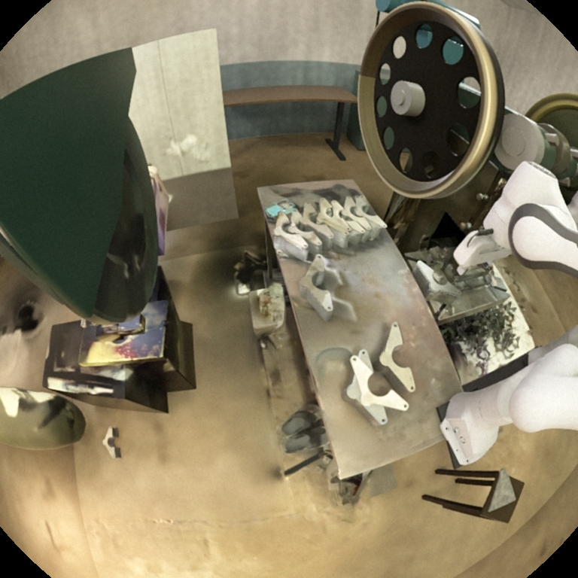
depth from camera for the plate seen at column 402, row 372
Use a full sentence.
Answer:
The plate seen at column 402, row 372 has a depth from the camera of 594 mm.
Who's farther from the camera here, pixel column 519, row 202 or pixel column 351, row 302? Use a full sentence.
Answer:
Of pixel column 519, row 202 and pixel column 351, row 302, the camera is farther from pixel column 351, row 302.
how far is it pixel column 519, row 202 to pixel column 209, row 492
Use a full sentence.
Answer:
The real-world distance between pixel column 519, row 202 and pixel column 209, row 492 is approximately 1683 mm.
